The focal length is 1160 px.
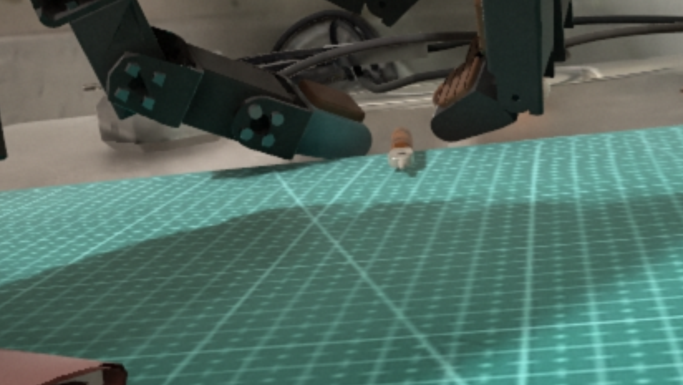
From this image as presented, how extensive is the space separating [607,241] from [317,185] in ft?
0.386

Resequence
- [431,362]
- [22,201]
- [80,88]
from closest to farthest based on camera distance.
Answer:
[431,362] → [22,201] → [80,88]

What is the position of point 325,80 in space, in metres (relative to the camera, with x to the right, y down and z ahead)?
(-0.008, -0.056, 0.590)

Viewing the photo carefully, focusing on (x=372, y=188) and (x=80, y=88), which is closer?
(x=372, y=188)

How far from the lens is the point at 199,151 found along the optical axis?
441mm

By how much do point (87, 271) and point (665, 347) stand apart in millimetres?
132

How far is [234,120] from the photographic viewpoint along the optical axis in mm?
337

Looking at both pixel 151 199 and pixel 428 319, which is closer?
pixel 428 319

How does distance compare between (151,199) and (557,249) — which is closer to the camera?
(557,249)

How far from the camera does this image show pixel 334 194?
294 mm

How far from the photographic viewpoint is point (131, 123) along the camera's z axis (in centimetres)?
45.1

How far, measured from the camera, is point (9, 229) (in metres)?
0.304

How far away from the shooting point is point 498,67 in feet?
1.098

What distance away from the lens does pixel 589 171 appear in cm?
28.2

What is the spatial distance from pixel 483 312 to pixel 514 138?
0.205 metres

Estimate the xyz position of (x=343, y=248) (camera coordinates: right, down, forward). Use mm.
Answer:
(1, 11, 232)

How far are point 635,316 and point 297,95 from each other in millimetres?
205

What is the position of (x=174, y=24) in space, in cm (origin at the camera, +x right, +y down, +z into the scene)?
(-9.7, -9.8, 68.9)

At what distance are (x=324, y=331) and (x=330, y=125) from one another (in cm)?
18.2

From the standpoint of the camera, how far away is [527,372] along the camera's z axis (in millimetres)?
147

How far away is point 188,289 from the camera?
0.214 meters

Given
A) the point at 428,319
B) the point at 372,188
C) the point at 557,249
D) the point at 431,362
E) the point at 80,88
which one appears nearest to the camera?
the point at 431,362

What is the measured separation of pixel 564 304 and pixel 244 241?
95 millimetres
